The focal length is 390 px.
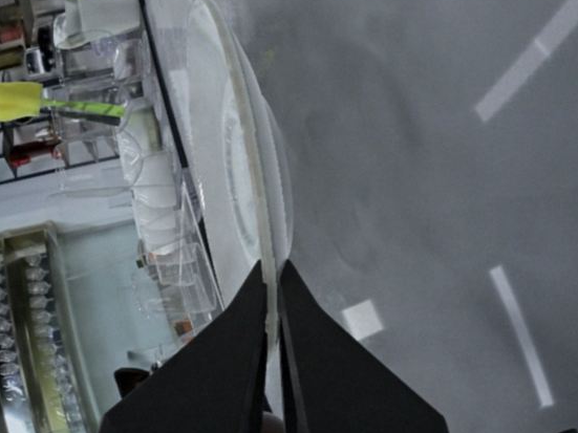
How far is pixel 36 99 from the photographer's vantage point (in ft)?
1.292

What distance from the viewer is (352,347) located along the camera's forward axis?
66 mm

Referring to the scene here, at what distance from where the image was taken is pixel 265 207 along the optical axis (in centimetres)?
9.0

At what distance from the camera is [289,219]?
0.444ft

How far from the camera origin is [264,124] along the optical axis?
100mm

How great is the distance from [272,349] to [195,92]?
14.6 centimetres

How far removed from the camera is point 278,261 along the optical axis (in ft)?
0.319

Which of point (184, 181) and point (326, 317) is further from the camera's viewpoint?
point (184, 181)

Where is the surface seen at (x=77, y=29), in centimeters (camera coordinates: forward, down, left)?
(47.3, -27.7, 31.8)

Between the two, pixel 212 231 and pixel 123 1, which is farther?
pixel 123 1

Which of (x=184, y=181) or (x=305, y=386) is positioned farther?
(x=184, y=181)

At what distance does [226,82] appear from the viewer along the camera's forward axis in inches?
6.46

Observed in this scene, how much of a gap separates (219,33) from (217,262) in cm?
14.9

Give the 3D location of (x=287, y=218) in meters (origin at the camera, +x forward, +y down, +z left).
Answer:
(0.135, 0.001, 0.000)

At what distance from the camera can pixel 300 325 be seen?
74 mm

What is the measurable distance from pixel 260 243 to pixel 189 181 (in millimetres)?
324

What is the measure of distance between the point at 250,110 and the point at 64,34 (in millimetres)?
569
